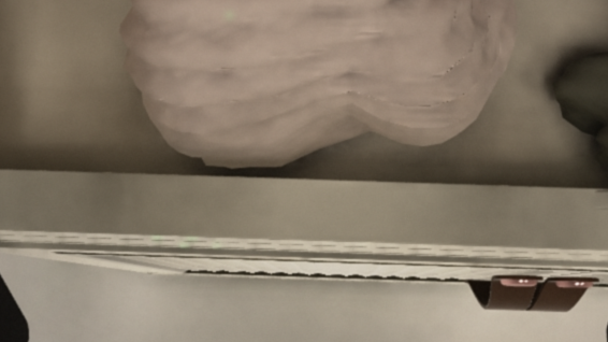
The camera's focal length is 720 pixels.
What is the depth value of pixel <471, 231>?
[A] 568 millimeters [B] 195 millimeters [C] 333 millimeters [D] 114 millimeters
B
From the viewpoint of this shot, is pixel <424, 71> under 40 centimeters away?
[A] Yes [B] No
A
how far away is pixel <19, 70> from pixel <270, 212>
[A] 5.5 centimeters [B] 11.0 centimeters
B
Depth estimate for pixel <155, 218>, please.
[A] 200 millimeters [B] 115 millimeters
A
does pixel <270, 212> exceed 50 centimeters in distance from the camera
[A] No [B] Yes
A
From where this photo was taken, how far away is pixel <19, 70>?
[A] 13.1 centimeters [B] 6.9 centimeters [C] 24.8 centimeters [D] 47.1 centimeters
C
